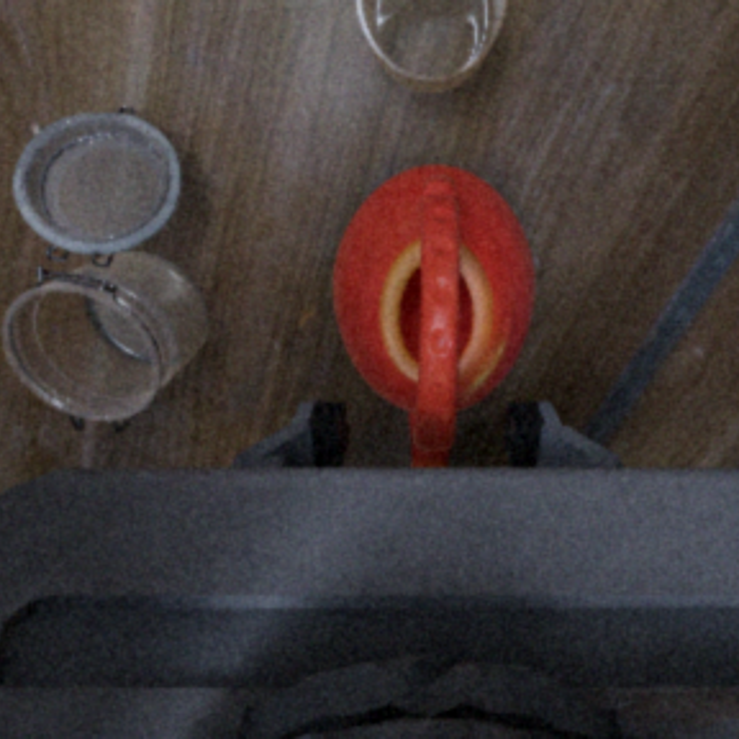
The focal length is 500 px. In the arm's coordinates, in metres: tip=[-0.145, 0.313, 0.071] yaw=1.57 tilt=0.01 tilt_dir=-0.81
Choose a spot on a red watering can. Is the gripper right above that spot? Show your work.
Red watering can: pixel (447, 327)
Where the gripper would land: (426, 389)
Error right in the image ≈ 0.008 m
Error up in the image ≈ 0.023 m
Image right, in the arm's axes = (cos(yaw), sin(yaw)) = (cos(1.57), sin(1.57)) = (0.001, 1.000)
Image up, in the arm's axes = (-sin(yaw), cos(yaw)) = (-1.000, 0.001)
Move = error right × image right + error up × image up = 0.008 × (0.001, 1.000) + 0.023 × (-1.000, 0.001) = (-0.023, 0.008) m
Goal = tip + move = (-0.145, 0.313) + (-0.023, 0.008) = (-0.168, 0.321) m
Distance to move = √((-0.023)² + 0.008²) = 0.024 m
Lined up (within 0.02 m)? 0.024 ≥ 0.02, so no
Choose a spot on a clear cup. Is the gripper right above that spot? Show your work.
Clear cup: pixel (381, 11)
Where the gripper would land: (426, 389)
Error right in the image ≈ -0.023 m
Error up in the image ≈ 0.139 m
Image right, in the arm's axes = (cos(yaw), sin(yaw)) = (cos(1.57), sin(1.57)) = (0.001, 1.000)
Image up, in the arm's axes = (-sin(yaw), cos(yaw)) = (-1.000, 0.001)
Move = error right × image right + error up × image up = -0.023 × (0.001, 1.000) + 0.139 × (-1.000, 0.001) = (-0.139, -0.023) m
Goal = tip + move = (-0.145, 0.313) + (-0.139, -0.023) = (-0.284, 0.290) m
Distance to move = √((-0.139)² + (-0.023)²) = 0.141 m
Lined up (within 0.02 m)? 0.141 ≥ 0.02, so no
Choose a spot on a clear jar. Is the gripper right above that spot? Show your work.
Clear jar: pixel (121, 360)
Where the gripper would land: (426, 389)
Error right in the image ≈ -0.207 m
Error up in the image ≈ -0.056 m (measured in the arm's xy plane; from this camera angle, the point appears above the landing spot)
Image right, in the arm's axes = (cos(yaw), sin(yaw)) = (cos(1.57), sin(1.57)) = (0.001, 1.000)
Image up, in the arm's axes = (-sin(yaw), cos(yaw)) = (-1.000, 0.001)
Move = error right × image right + error up × image up = -0.207 × (0.001, 1.000) + (-0.056) × (-1.000, 0.001) = (0.056, -0.207) m
Goal = tip + move = (-0.145, 0.313) + (0.056, -0.207) = (-0.089, 0.106) m
Distance to move = √(0.056² + (-0.207)²) = 0.214 m
Lined up (within 0.02 m)? 0.214 ≥ 0.02, so no
